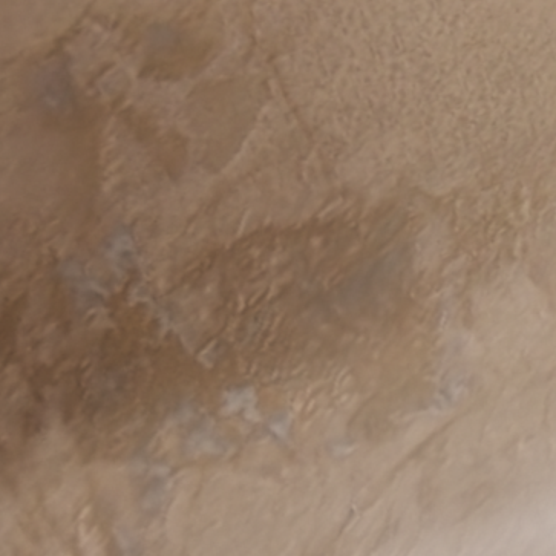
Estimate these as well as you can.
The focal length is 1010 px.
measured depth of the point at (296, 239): 7 inches
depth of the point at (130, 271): 7 inches
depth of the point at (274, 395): 7 inches
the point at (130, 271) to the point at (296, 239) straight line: 1 inch
